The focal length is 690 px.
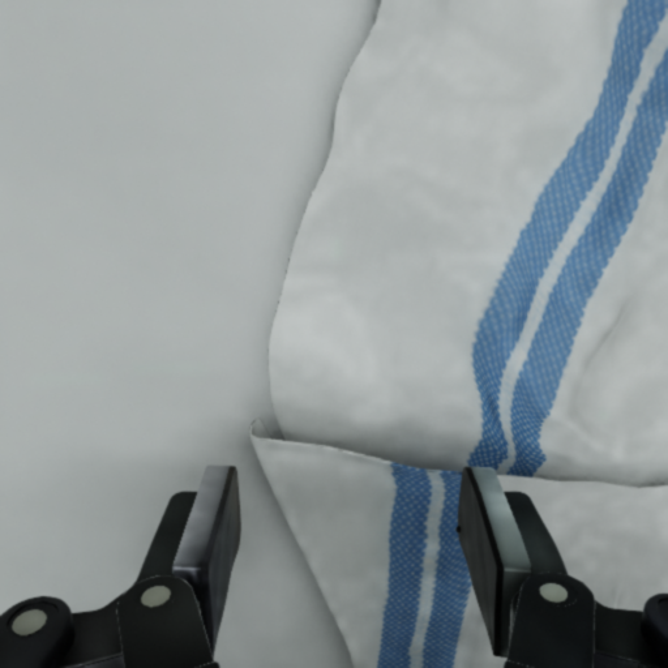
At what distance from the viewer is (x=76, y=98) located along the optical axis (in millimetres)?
176

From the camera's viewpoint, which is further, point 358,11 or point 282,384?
point 282,384

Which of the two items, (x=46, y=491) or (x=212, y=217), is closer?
(x=212, y=217)

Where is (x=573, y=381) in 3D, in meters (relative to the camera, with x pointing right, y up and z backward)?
(0.065, -0.013, -0.187)

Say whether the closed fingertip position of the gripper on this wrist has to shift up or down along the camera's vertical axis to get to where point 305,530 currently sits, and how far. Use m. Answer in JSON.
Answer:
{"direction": "down", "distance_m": 0.025}

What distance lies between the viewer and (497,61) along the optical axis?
16.9 cm

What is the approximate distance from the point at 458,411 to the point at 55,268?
121mm

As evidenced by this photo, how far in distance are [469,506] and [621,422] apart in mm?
70

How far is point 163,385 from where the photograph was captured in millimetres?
206

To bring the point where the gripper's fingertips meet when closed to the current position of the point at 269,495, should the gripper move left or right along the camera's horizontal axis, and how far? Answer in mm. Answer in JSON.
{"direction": "left", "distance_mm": 25}

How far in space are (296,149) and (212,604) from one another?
0.374 ft

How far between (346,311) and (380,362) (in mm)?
18

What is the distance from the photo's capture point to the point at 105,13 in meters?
0.17

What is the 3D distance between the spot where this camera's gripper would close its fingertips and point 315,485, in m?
0.05

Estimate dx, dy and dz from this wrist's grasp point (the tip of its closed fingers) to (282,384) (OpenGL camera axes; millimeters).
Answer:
(-19, 21, -40)

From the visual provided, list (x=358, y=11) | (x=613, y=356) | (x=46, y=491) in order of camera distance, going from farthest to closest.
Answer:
(x=46, y=491), (x=613, y=356), (x=358, y=11)

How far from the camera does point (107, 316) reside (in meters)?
0.20

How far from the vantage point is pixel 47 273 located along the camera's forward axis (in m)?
0.19

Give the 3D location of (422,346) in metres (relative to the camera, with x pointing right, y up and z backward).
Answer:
(0.024, -0.003, -0.190)

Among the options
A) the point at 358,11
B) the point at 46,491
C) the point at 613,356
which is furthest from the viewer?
the point at 46,491

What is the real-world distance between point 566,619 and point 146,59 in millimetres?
156

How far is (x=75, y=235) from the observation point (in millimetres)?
189

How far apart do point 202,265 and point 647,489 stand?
0.14 m

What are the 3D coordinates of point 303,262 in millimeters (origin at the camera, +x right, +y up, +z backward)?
(-8, 20, -189)

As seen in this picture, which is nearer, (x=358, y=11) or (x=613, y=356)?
(x=358, y=11)

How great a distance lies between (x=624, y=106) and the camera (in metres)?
0.17

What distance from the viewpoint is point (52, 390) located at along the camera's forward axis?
0.20 metres
